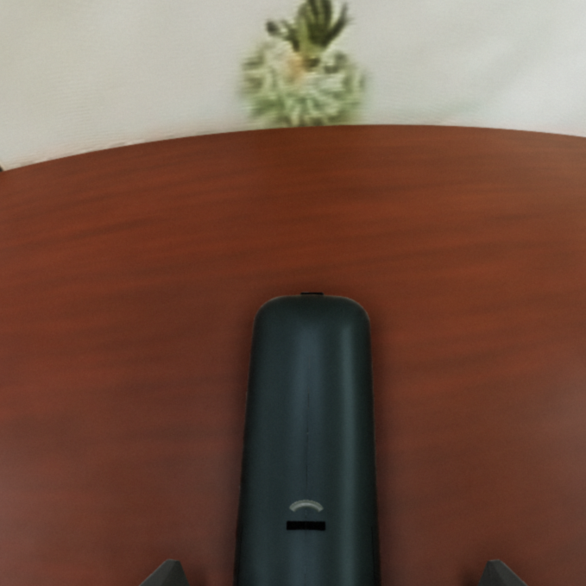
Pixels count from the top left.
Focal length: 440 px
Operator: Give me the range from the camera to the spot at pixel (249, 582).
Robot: That's 10cm.
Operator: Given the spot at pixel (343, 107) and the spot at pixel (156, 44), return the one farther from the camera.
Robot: The spot at pixel (343, 107) is farther.
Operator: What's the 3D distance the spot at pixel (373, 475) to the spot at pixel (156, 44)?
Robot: Looks like 23cm.
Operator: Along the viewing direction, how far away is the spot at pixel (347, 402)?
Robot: Close to 13cm.
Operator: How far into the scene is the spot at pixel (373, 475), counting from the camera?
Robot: 12cm.
